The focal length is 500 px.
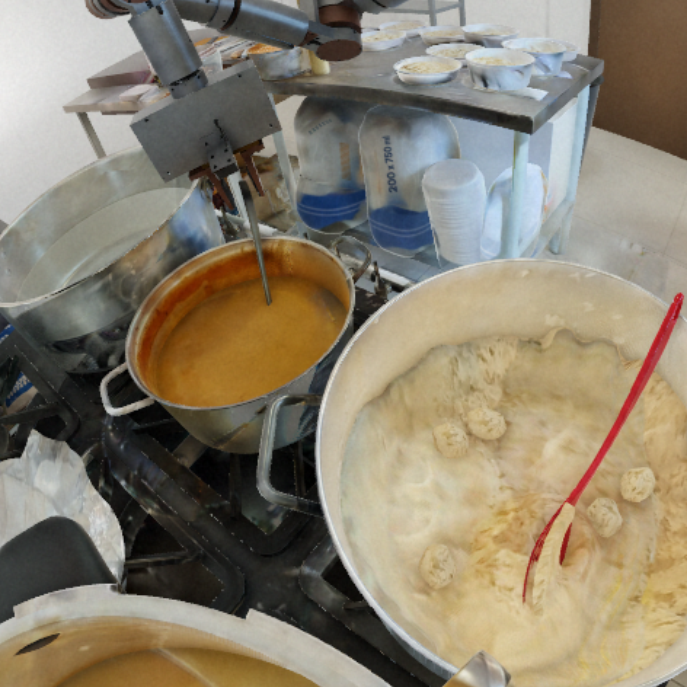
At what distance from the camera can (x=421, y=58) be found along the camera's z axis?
128.1cm

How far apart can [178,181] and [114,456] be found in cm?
49.3

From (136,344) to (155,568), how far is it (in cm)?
32.3

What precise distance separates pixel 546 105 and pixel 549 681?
3.886ft

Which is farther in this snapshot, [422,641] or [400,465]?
[400,465]

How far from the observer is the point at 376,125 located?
1422 mm

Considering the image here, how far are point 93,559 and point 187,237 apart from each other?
0.49 meters

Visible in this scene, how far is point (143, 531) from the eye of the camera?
25.64 inches

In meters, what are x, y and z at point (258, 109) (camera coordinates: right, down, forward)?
(-0.090, -0.254, 0.493)

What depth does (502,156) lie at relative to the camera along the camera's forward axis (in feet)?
5.13

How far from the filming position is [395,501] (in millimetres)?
423

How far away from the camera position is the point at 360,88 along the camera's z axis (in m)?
1.25

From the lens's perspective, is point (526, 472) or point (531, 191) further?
point (531, 191)

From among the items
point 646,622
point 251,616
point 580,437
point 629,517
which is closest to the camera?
point 251,616

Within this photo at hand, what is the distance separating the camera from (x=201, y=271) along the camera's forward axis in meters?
0.61

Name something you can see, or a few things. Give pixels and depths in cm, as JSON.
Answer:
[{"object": "black gas stove", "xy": [265, 582], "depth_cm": 45.3}]

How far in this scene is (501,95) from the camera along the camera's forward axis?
1110 millimetres

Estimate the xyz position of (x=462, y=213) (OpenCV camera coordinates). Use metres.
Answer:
(0.332, -0.376, 1.357)
